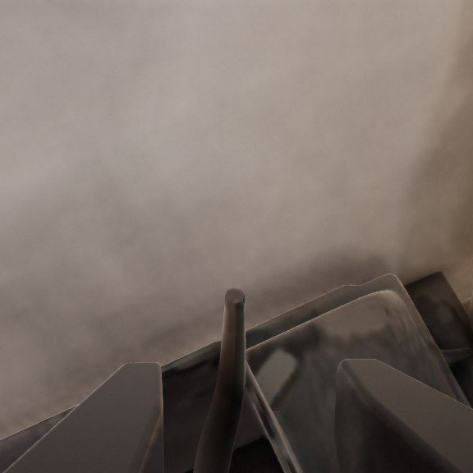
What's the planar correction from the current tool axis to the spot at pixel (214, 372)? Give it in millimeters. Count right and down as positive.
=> [-1, 16]
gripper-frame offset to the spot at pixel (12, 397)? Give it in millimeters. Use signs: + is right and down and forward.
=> [-44, 61, 116]
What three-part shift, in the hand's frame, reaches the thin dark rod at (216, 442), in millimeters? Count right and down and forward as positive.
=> [-1, 26, 35]
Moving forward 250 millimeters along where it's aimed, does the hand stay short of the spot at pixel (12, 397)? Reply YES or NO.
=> NO.
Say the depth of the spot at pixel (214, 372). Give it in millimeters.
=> 154
